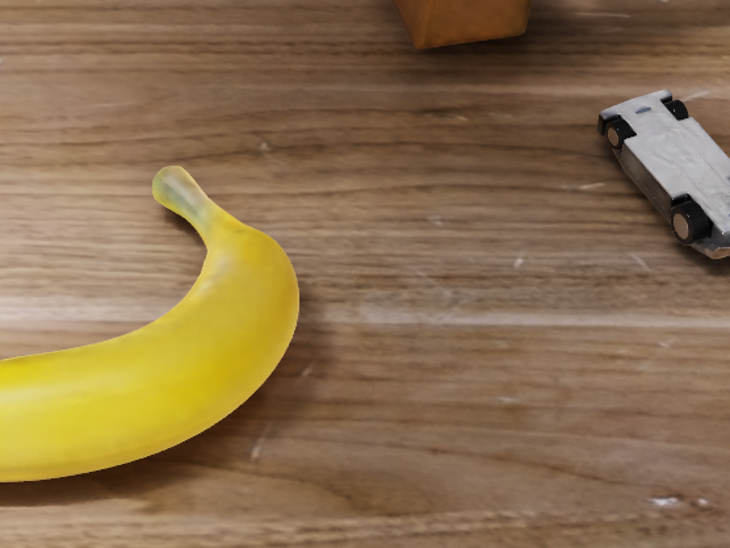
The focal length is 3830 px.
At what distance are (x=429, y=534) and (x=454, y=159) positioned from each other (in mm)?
164

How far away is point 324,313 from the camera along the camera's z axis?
1207 mm

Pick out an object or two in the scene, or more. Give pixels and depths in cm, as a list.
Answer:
- yellow banana (142, 409): 112.6 cm

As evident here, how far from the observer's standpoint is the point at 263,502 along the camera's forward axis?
3.769 feet

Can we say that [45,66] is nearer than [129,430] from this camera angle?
No

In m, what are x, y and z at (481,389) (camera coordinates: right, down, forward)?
(0.036, 0.036, 1.194)

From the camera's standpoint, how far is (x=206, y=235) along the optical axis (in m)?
1.201

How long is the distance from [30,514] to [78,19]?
220 mm

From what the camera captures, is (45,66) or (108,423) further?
(45,66)

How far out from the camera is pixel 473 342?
1.208 meters

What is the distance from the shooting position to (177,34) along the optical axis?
128.8cm

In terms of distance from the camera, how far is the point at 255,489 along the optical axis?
1.152 metres

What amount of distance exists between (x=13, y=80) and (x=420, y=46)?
0.139m

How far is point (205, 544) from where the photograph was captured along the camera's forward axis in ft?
3.721

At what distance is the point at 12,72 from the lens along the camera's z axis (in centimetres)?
126.4

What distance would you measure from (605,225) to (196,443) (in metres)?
0.172

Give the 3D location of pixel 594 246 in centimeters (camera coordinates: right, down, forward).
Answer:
(7.4, -0.9, 124.5)
